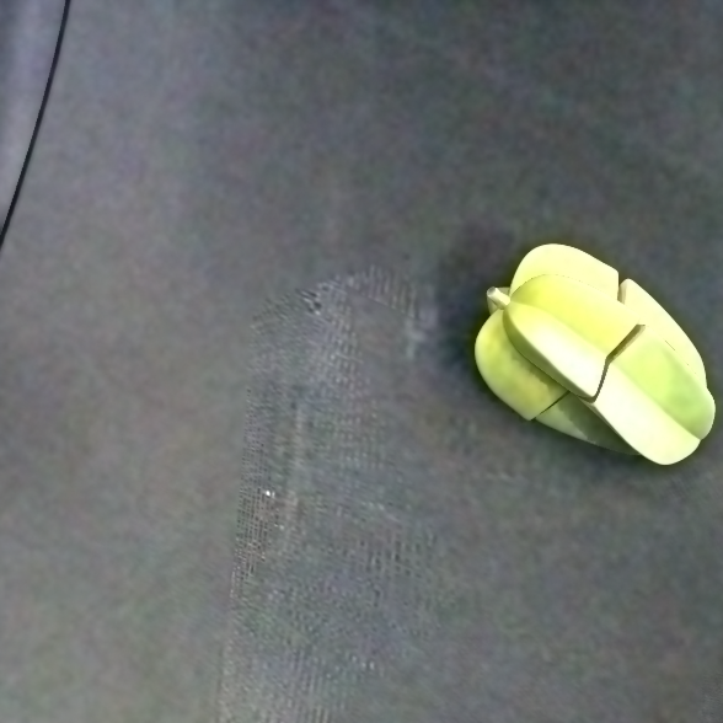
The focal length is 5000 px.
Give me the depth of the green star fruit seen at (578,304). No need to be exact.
~1.4 m
